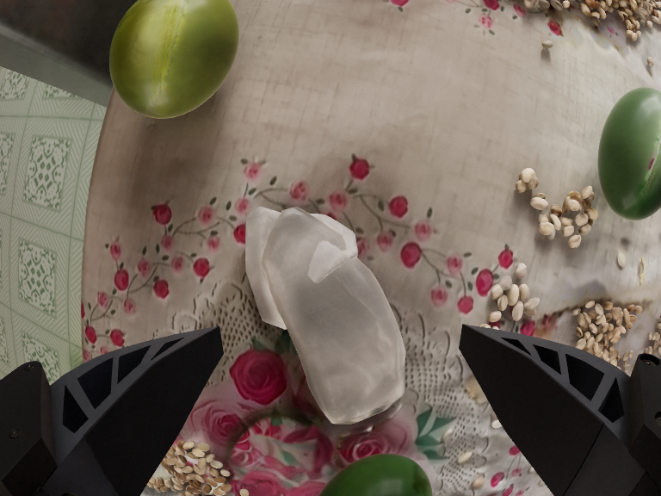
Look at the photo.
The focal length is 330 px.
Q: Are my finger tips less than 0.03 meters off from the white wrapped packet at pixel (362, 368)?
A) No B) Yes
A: A)
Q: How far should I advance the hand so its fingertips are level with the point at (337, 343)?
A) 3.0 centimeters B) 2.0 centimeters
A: A)
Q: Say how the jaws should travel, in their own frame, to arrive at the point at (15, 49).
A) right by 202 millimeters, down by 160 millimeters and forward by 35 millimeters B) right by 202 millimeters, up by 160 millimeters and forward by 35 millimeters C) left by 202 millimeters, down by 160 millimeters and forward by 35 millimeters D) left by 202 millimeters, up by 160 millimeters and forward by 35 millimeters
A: D)
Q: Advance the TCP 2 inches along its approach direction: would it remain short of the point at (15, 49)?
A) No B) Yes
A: A)
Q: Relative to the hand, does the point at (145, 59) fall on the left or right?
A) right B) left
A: B)
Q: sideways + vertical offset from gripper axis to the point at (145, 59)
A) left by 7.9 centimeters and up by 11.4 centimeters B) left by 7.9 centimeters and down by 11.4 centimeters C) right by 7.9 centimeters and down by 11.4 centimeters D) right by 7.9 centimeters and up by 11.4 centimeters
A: A)
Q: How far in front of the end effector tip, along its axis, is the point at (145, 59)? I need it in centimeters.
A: 1.6 centimeters.
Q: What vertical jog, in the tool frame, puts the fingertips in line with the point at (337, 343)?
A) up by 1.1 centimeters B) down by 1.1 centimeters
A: B)
